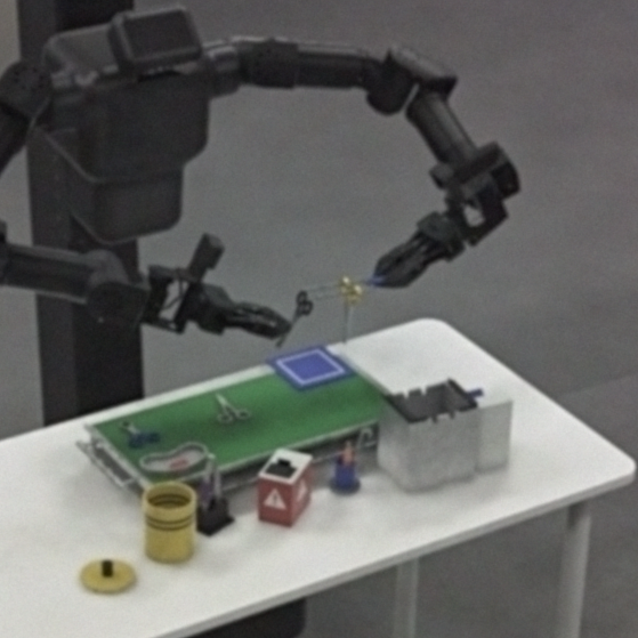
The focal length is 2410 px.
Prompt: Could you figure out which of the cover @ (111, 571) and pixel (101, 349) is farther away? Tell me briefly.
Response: Pixel (101, 349) is farther.

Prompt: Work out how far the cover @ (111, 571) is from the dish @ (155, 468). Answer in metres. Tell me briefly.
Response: The distance is about 0.24 metres.

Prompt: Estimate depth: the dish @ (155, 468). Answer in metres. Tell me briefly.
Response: Depth: 4.00 metres.

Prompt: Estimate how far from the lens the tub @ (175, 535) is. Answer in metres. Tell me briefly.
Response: Around 3.86 metres.

